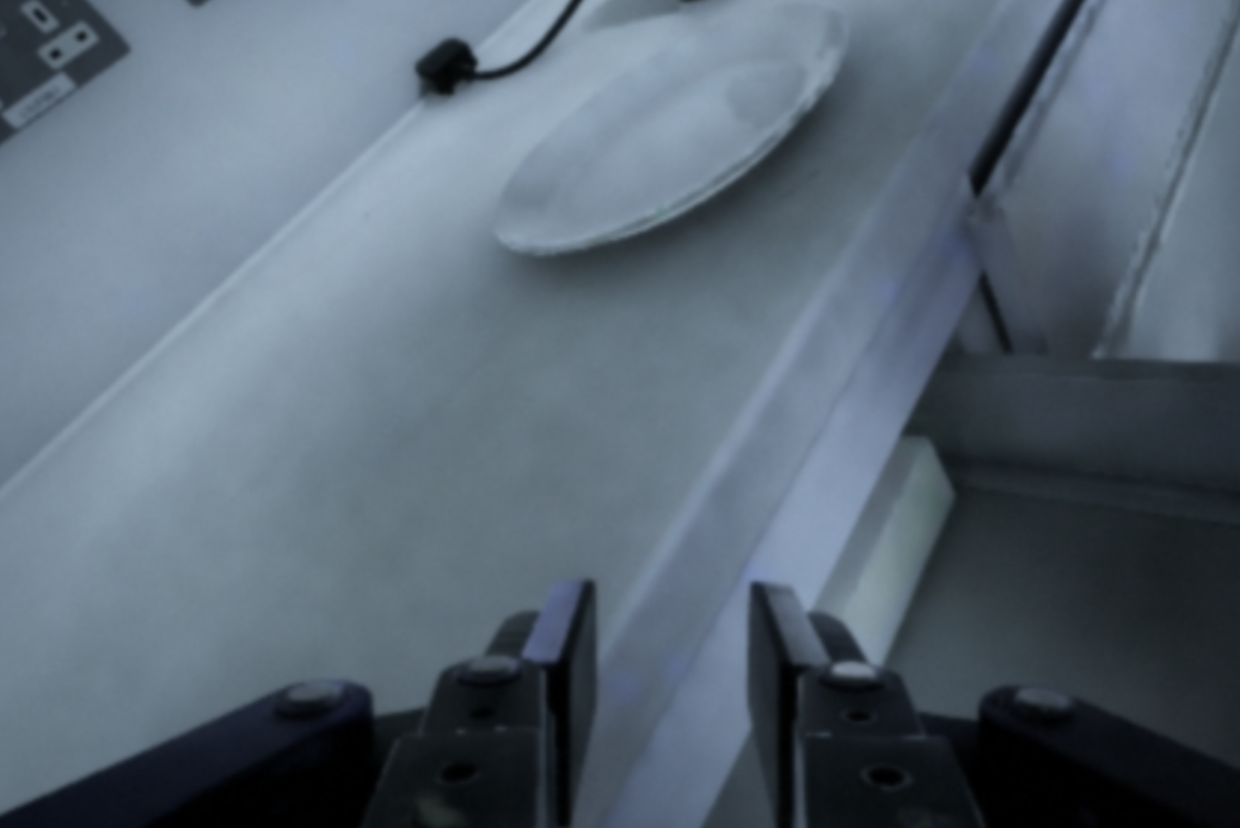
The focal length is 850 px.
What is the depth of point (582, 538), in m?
0.255
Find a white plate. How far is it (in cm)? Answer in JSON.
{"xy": [588, 167], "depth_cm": 45.3}
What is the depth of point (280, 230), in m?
0.713
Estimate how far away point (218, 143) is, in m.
0.674
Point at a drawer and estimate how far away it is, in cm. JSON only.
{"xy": [1033, 238], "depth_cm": 40.7}
